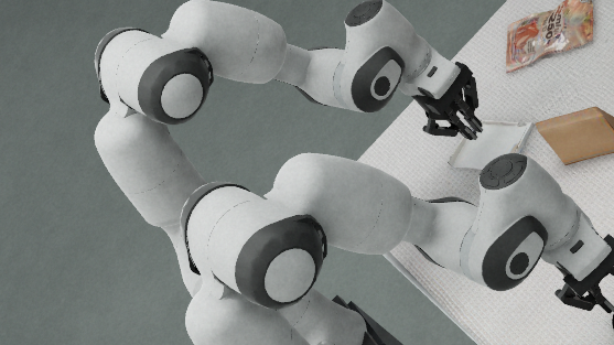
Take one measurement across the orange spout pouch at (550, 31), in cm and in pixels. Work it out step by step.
Real size ≈ 17.8 cm
Endpoints: (507, 48), (593, 15)
Size in the image = √((593 − 507)² + (48 − 15)²) = 92 px
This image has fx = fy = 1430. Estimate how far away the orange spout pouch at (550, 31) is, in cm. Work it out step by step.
Depth = focal length × real size ÷ size in the image = 1430 × 17.8 ÷ 92 = 276.7 cm
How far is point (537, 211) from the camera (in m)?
1.914
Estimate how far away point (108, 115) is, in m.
2.115
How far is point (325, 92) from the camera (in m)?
2.352
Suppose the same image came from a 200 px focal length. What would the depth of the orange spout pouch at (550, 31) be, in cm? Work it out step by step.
Depth = focal length × real size ÷ size in the image = 200 × 17.8 ÷ 92 = 38.7 cm
